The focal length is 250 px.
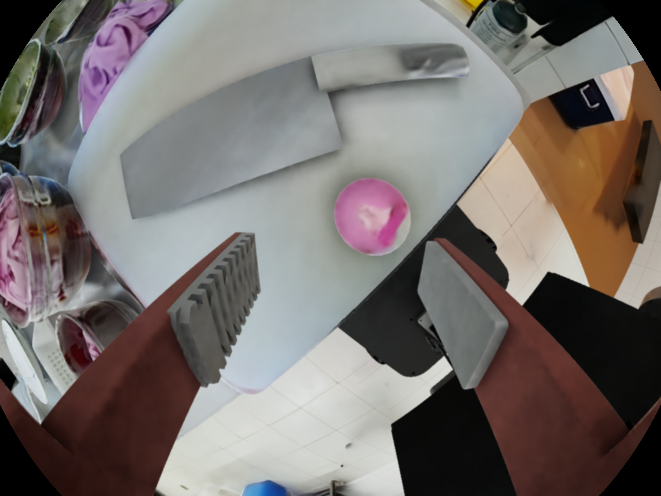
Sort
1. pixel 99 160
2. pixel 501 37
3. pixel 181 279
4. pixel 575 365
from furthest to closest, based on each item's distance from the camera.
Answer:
pixel 501 37
pixel 99 160
pixel 181 279
pixel 575 365

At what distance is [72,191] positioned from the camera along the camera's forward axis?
180 mm

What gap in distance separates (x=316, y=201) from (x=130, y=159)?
0.183 m

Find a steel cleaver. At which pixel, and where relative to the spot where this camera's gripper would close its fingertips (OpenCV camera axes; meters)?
[234,130], offset (-0.074, -0.092, 0.087)

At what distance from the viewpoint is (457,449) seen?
0.572ft

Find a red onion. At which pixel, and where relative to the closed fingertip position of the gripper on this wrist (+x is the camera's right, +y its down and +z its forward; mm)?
(377, 205), offset (24, -29, 62)

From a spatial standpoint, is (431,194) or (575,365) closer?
(575,365)

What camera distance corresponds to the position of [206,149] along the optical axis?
167 mm

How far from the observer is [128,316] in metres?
0.206

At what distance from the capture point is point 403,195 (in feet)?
0.584

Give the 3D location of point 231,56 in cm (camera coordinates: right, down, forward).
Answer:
(-8.4, -16.1, 15.8)

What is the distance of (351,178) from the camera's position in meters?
0.177

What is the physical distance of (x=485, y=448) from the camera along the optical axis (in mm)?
152

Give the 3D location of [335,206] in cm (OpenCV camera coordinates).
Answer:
(0.3, -2.6, 15.4)

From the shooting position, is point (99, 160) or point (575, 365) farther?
point (99, 160)

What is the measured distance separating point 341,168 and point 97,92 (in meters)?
0.318

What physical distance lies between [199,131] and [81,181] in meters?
0.181

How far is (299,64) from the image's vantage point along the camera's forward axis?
0.492ft

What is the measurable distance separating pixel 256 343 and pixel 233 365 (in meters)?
0.039
